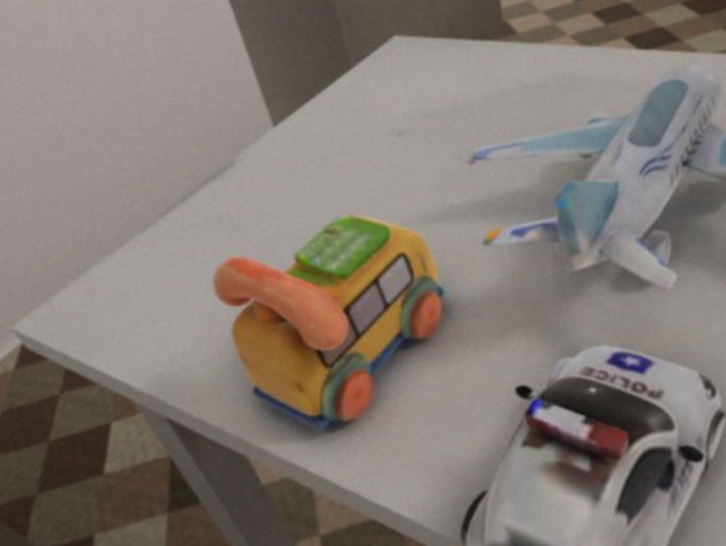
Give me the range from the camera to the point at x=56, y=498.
Approximately 1.546 m
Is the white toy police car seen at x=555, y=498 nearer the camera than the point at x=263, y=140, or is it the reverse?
The white toy police car seen at x=555, y=498
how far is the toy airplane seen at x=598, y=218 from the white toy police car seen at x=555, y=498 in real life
Approximately 0.169 m
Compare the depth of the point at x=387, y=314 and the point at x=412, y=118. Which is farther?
The point at x=412, y=118
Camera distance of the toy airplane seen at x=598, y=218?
Approximately 0.369 m
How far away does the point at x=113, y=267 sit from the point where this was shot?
Approximately 0.558 m
